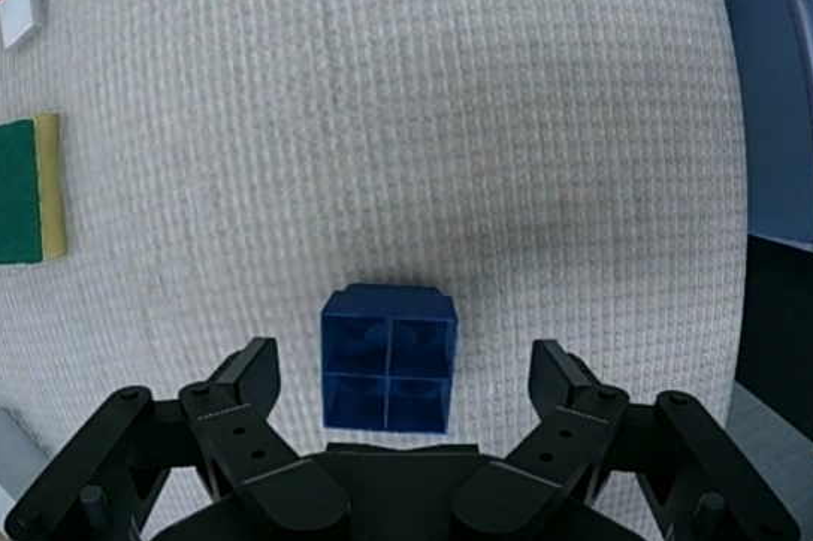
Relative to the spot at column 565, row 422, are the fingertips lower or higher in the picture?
Higher

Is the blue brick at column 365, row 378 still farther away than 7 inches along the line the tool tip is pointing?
Nope

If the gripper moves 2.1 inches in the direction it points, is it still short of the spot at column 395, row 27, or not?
Yep

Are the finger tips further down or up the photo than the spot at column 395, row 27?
Down

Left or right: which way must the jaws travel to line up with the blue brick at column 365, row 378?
Left

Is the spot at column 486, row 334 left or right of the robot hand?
Right

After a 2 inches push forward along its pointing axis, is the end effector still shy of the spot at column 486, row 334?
Yep

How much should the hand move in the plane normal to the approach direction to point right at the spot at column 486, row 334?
Right 1.9 inches / down 1.3 inches

